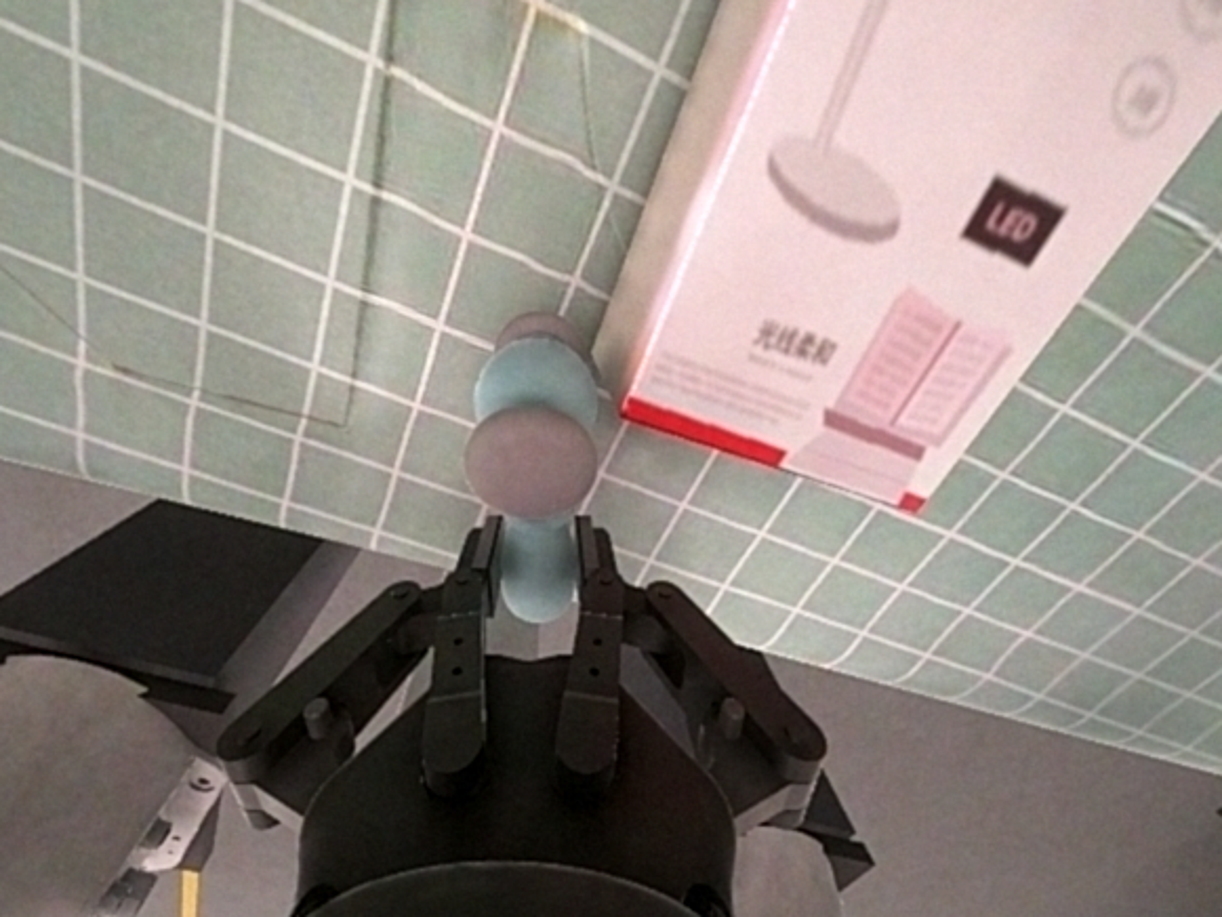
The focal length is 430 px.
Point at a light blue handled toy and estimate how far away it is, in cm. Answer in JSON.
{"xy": [541, 415], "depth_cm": 9.7}
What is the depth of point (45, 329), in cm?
18.8
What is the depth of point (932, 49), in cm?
8.8
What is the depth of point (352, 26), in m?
0.148
